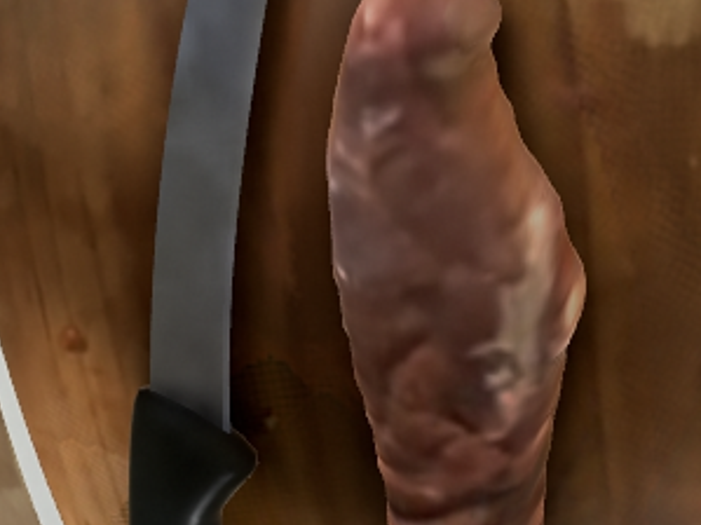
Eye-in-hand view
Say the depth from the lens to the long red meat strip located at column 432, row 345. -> 11.6 centimetres
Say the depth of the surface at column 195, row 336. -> 14.1 centimetres
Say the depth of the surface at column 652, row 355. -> 12.6 centimetres
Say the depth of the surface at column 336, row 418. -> 14.5 centimetres
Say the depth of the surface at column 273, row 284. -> 14.4 centimetres
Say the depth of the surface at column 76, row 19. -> 14.5 centimetres
